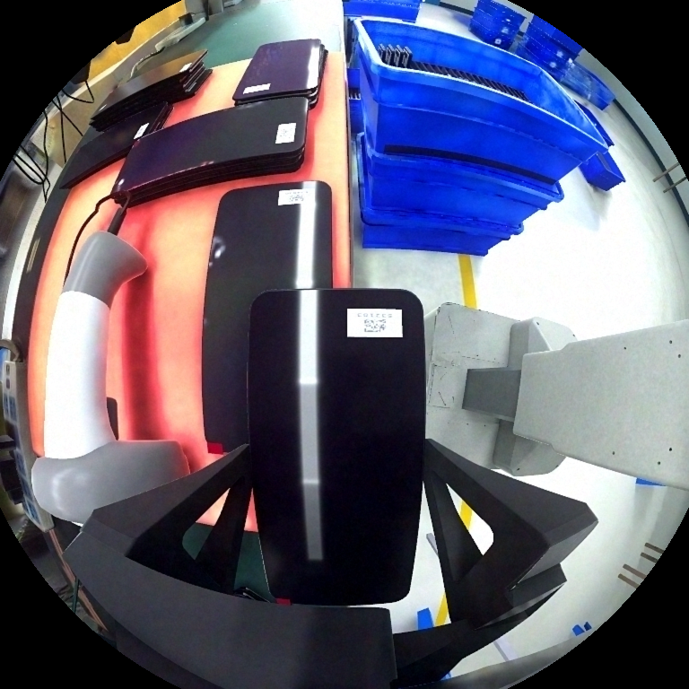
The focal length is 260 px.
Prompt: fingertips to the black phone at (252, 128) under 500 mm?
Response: Yep.

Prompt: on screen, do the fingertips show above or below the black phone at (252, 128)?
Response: Below.

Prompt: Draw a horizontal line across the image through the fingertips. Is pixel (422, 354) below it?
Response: Nope.

